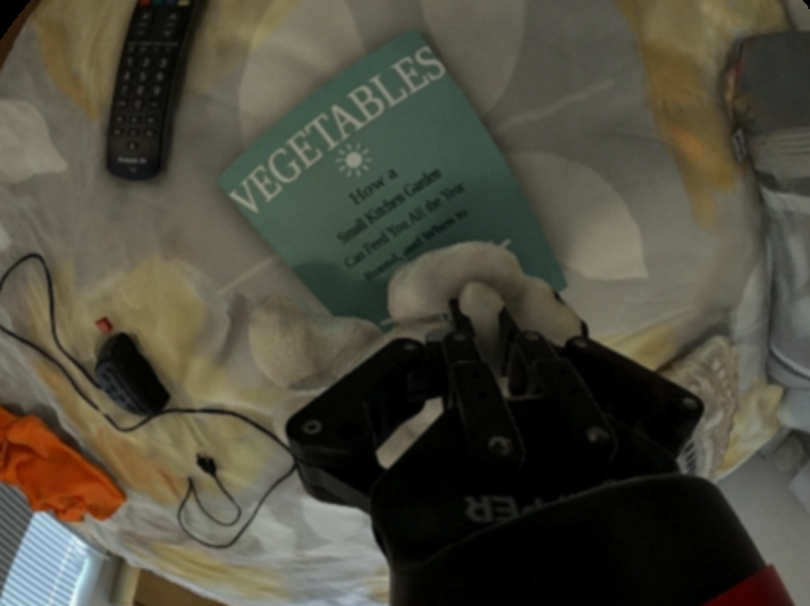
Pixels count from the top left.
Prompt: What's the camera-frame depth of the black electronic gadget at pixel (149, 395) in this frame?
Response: 292 mm.

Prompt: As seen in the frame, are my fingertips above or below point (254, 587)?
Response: Above.

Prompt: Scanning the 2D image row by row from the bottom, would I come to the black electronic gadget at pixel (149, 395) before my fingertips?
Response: Yes.

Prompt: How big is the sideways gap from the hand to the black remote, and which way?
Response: Left by 207 mm.

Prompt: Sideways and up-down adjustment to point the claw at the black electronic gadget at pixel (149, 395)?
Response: Left by 313 mm / down by 127 mm.

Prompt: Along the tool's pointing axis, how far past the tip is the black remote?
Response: 60 mm.

